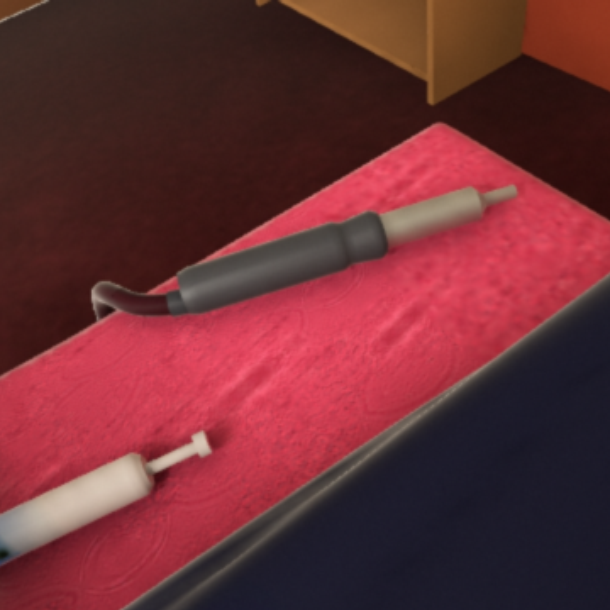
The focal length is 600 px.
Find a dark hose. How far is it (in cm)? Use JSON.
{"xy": [127, 304], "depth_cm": 36.0}
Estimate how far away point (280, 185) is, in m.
1.615
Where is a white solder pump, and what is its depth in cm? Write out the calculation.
Location: (121, 483)
Opposite edges: (42, 494), (62, 537)
Span in the image = sqrt((62 - 42)^2 + (537 - 494)^2) = 47 px
True span ≈ 2.2 cm
Depth = focal length * true span / span in the image = 600 * 2.2 / 47 = 28.1 cm
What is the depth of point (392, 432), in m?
0.204
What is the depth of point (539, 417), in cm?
17.7
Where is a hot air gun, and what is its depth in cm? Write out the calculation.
Location: (307, 263)
Opposite edges: (166, 299), (516, 190)
Span in the image = sqrt((516 - 166)^2 + (299 - 190)^2) = 367 px
True span ≈ 21.6 cm
Depth = focal length * true span / span in the image = 600 * 21.6 / 367 = 35.3 cm
